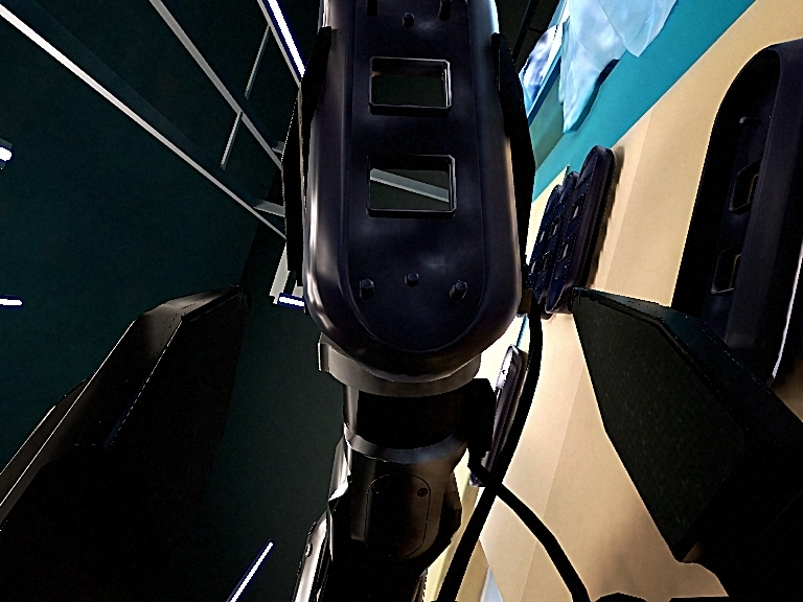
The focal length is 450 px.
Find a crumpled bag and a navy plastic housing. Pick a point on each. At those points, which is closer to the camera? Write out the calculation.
Crumpled bag: at (583, 72), depth ≈ 57.2 cm
Navy plastic housing: at (583, 198), depth ≈ 38.6 cm
Depths: 38.6 < 57.2
Closer: navy plastic housing
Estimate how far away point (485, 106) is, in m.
0.14
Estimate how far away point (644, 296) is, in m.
0.27
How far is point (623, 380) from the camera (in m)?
0.08
